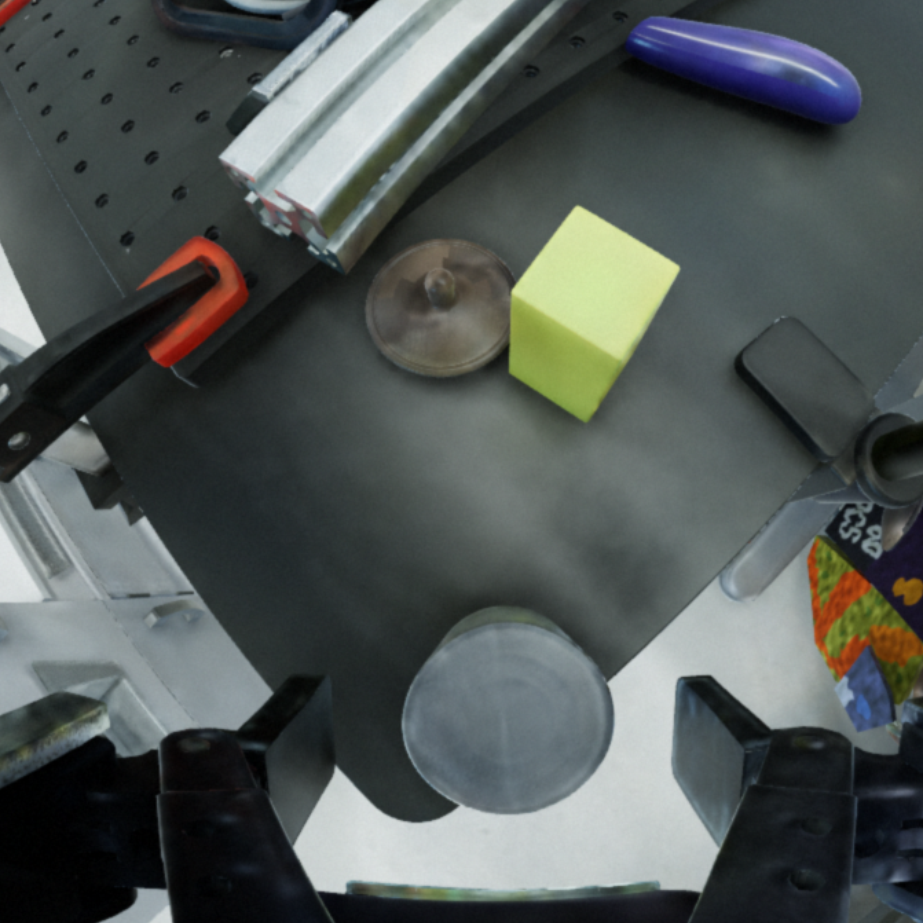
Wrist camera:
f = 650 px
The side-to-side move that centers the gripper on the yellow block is 0.013 m to the right.
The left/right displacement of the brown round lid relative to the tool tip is 0.013 m to the left.
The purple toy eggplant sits 0.235 m from the gripper's fingertips.
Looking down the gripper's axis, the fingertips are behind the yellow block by 0.016 m.
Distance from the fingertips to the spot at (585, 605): 0.071 m.
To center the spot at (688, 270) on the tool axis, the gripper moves 0.065 m to the right and 0.115 m up.
